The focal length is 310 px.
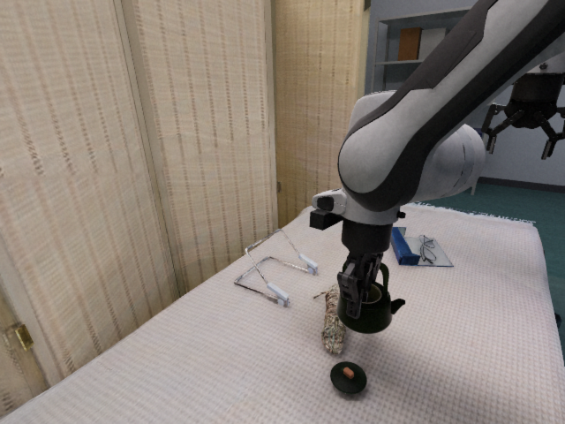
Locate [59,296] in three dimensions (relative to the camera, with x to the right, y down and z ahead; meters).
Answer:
(-0.431, 0.163, 0.594)

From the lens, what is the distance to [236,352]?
1.956ft

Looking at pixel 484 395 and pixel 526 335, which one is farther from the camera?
pixel 526 335

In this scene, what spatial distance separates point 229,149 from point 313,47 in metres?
0.697

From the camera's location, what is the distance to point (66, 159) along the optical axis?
596 millimetres

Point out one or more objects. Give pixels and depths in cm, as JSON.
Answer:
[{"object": "dark green teapot lid", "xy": [352, 379], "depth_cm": 51.3}, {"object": "eyeglasses", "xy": [425, 252], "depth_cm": 86.6}]

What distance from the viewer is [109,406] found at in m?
0.504

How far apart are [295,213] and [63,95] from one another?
1249mm

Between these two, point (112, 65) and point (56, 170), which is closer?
point (56, 170)

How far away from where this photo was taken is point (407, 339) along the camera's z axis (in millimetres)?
609

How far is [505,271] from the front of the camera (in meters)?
0.799

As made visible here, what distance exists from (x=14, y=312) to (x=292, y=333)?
0.490m

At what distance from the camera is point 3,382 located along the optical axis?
530 millimetres

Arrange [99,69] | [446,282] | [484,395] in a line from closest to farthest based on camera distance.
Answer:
[484,395], [99,69], [446,282]

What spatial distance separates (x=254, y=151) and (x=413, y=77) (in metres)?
0.828

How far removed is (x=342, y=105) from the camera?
1.358m

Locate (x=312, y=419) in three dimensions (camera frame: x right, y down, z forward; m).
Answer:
(0.047, 0.320, 0.475)

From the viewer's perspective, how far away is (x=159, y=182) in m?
0.879
